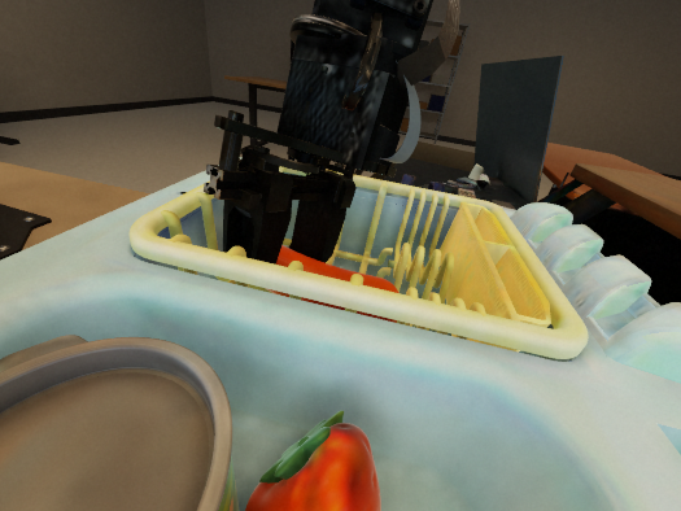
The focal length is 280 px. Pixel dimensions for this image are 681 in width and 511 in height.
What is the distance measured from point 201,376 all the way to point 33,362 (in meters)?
0.041

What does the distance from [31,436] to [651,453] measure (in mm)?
149

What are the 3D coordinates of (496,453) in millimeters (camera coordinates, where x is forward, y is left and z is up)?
(94, -50, -62)

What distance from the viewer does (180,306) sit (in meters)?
0.100

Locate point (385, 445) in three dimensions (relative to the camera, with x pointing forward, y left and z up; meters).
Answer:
(0.114, -0.018, -0.072)

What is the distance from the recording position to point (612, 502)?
0.211 feet

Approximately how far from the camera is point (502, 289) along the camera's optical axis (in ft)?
0.368

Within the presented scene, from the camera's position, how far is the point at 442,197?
19.4 cm

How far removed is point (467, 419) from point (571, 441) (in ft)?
0.094

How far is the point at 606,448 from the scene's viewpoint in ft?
0.241

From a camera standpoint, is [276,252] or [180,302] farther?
[276,252]

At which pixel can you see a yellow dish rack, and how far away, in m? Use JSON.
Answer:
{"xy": [490, 261], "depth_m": 0.129}

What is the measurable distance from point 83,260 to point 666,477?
0.182 m

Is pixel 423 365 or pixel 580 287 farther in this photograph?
pixel 580 287

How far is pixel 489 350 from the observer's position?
0.309ft

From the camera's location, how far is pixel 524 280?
0.404 ft

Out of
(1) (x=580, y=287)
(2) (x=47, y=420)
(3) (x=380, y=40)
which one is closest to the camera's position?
(2) (x=47, y=420)

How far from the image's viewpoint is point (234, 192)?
0.105 m
